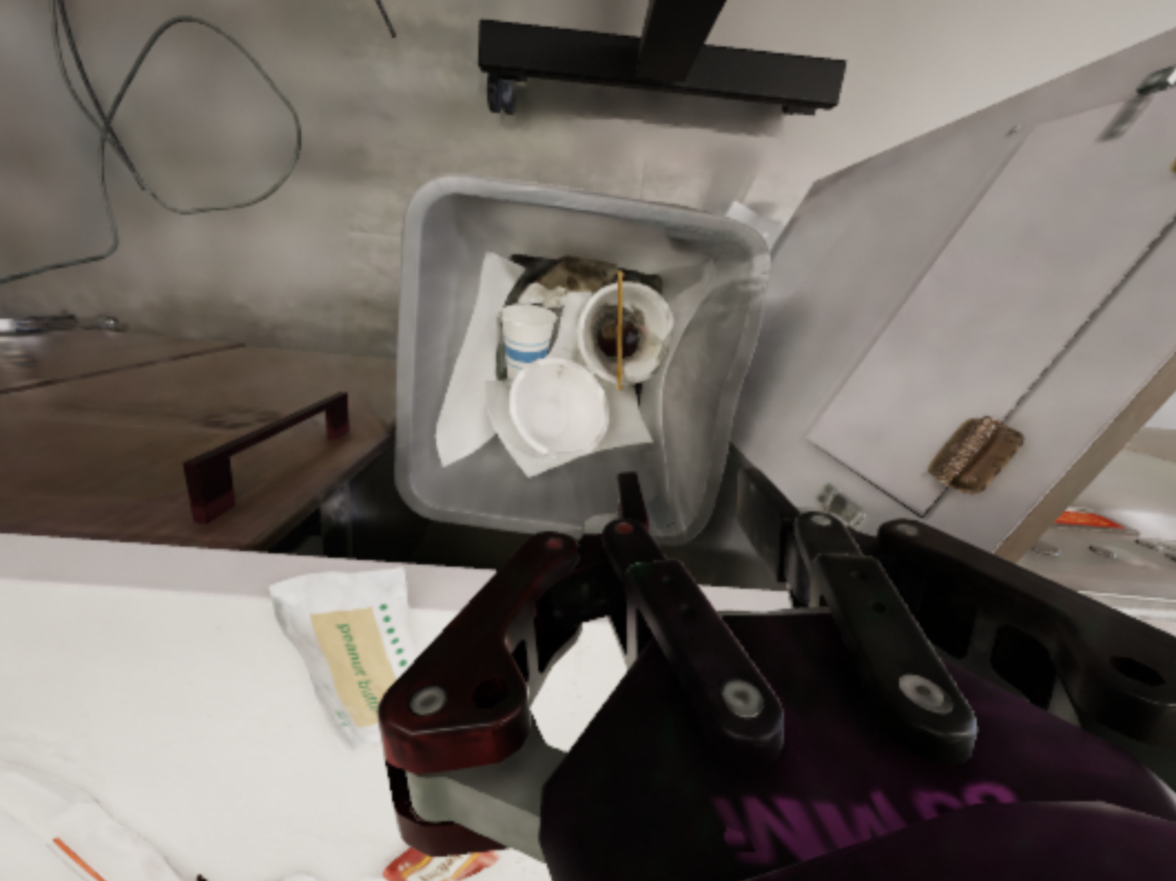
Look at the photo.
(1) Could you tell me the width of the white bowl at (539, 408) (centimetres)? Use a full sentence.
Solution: The real width of the white bowl at (539, 408) is about 15.4 cm.
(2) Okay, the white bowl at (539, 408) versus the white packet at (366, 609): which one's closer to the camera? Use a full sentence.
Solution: Of the white bowl at (539, 408) and the white packet at (366, 609), the one in front from the camera's view is the white packet.
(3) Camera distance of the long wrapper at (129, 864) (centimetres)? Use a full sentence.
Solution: The camera sees the long wrapper at (129, 864) at a depth of 27.2 cm.
